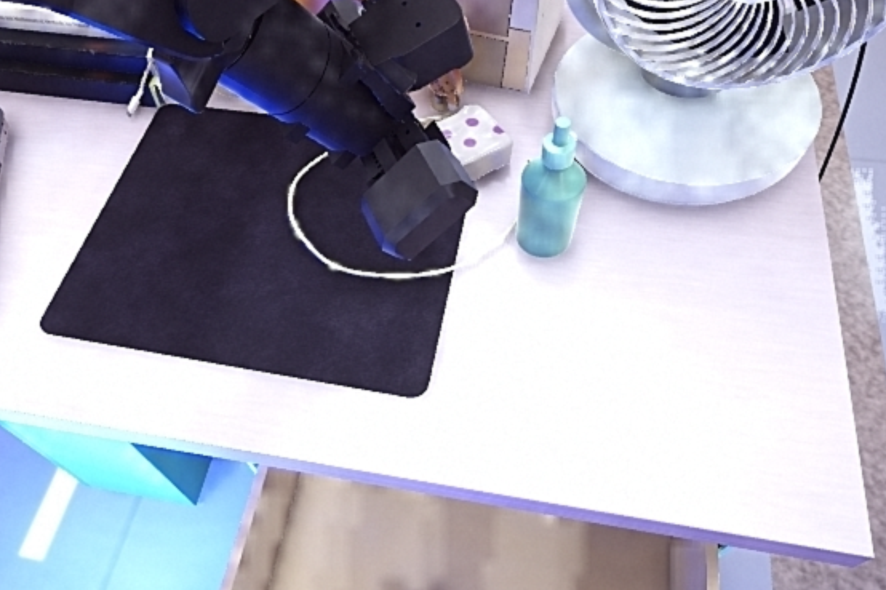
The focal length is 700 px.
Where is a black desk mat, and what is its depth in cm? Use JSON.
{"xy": [179, 211], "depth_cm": 57.6}
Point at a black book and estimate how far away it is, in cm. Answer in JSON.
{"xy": [112, 50], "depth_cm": 62.8}
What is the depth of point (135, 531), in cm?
120.8
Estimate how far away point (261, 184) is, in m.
0.585
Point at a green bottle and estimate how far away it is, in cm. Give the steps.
Position in the image: (554, 208)
Opposite edges: (521, 179), (582, 195)
Size in pixels = √((582 - 521)² + (195 - 179)²) = 63 px
Physical size ≈ 4.2 cm
Distance from the camera = focal length · physical size / size in pixels = 700 · 4.2 / 63 = 46.7 cm
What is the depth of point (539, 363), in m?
0.481
